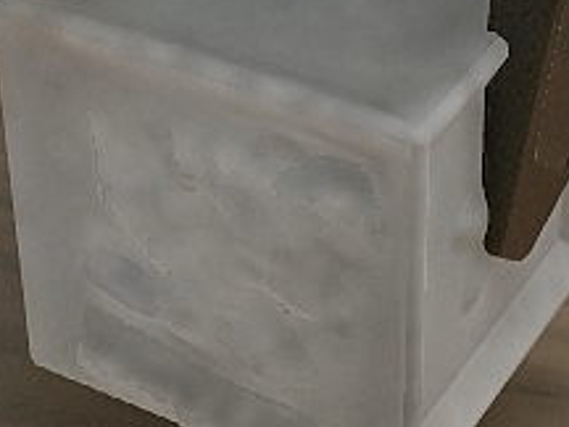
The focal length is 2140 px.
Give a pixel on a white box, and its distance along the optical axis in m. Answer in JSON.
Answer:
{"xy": [256, 193], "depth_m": 0.223}

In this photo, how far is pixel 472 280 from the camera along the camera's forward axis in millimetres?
240

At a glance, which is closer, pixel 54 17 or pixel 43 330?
pixel 54 17

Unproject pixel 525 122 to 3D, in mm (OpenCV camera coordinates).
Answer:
(25, -10, 225)

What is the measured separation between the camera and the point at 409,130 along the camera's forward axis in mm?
207

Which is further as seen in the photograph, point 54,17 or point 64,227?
point 64,227

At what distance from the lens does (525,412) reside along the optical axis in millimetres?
286

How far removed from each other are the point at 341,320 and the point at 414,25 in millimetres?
32

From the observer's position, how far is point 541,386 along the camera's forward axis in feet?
0.954

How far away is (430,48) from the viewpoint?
0.731 ft

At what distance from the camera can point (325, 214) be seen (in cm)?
21.9

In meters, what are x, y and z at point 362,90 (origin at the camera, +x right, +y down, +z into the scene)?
(0.008, -0.012, 0.217)

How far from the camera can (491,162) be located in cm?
23.0

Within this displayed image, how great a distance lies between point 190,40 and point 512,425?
86mm

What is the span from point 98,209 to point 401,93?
43mm

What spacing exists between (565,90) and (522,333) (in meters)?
0.036

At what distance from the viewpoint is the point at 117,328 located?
250 mm
